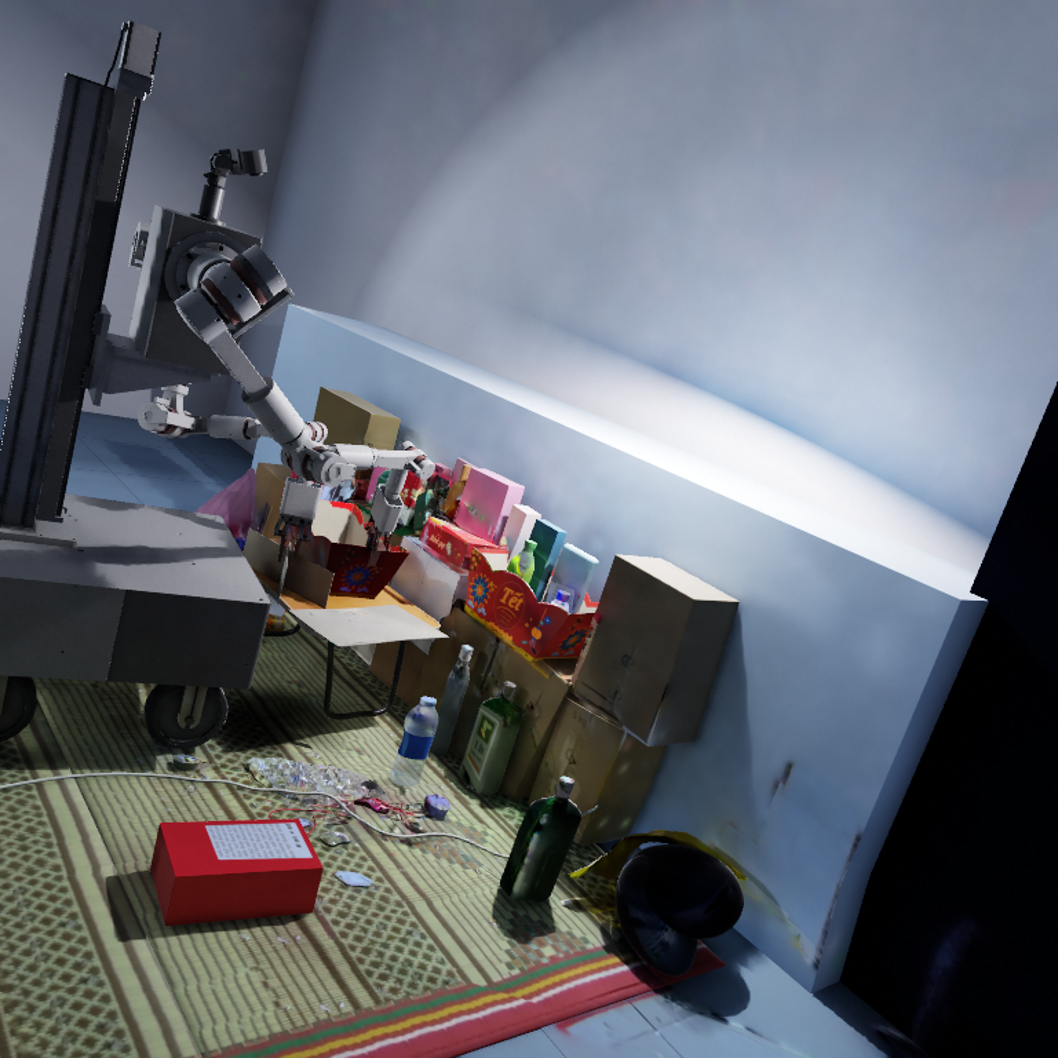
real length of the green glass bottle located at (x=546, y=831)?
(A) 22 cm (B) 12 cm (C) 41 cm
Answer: A
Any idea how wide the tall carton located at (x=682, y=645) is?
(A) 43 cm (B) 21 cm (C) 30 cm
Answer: C
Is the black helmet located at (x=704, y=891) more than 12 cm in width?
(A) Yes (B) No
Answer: A
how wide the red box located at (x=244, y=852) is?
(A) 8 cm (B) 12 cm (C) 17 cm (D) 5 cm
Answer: C
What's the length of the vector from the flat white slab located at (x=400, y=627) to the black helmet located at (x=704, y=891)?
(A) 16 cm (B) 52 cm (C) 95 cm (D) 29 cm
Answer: C
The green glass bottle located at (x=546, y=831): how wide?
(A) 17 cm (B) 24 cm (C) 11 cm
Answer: C
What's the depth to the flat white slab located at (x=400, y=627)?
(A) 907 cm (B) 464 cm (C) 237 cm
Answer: C
